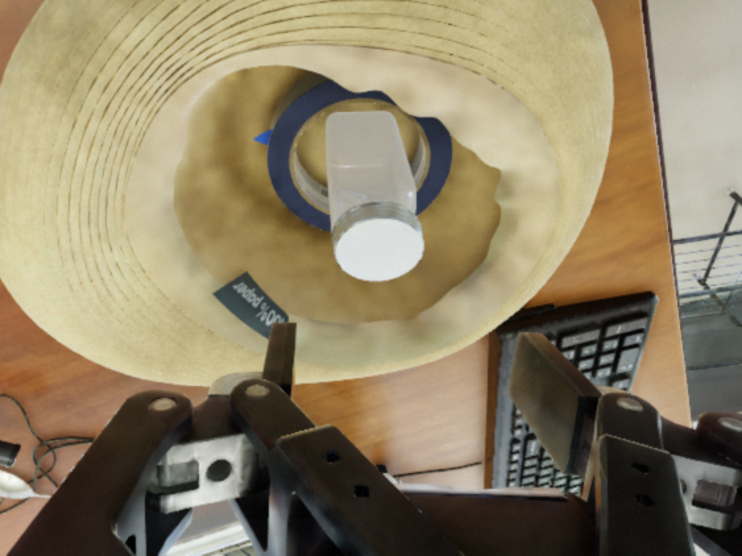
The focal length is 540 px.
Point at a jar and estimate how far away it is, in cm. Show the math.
Pixel: (373, 144)
Endpoints: (326, 172), (409, 166)
Size in the image = √((409 - 326)² + (172 - 166)²) = 83 px
Real size ≈ 4.3 cm
Distance from the camera = focal length × real size / size in the image = 540 × 4.3 / 83 = 28.0 cm
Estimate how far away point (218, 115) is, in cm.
31.2
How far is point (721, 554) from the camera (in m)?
0.109
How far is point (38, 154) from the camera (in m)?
0.186
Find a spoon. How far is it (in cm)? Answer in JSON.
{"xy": [7, 489], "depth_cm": 55.6}
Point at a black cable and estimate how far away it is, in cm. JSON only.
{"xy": [77, 443], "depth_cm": 52.3}
